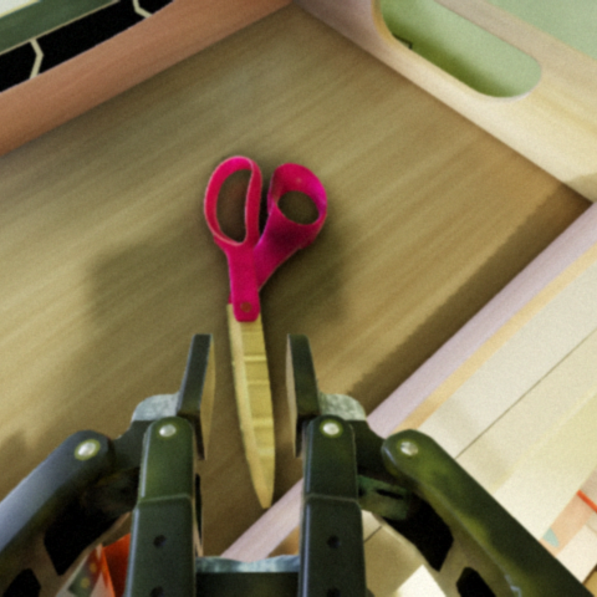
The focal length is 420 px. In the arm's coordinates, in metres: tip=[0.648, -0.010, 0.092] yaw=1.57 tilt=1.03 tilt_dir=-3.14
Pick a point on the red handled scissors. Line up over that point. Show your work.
Red handled scissors: at (258, 428)
Where the gripper would land: (254, 404)
Error right in the picture: about 0.002 m
Error up in the picture: about -0.013 m
Picture right, in the arm's axes = (cos(yaw), sin(yaw)) = (cos(1.57), sin(1.57)) = (0.001, 1.000)
Picture up, in the arm's axes = (-sin(yaw), cos(yaw)) = (-1.000, 0.001)
Move = error right * picture right + error up * picture up = 0.002 * (0.001, 1.000) + (-0.013) * (-1.000, 0.001) = (0.013, 0.002) m
Goal = tip + move = (0.648, -0.010) + (0.013, 0.002) = (0.661, -0.008) m
Distance to move = sqrt(0.013^2 + 0.002^2) = 0.013 m
Lined up already (within 0.02 m)? 0.013 < 0.02, so yes
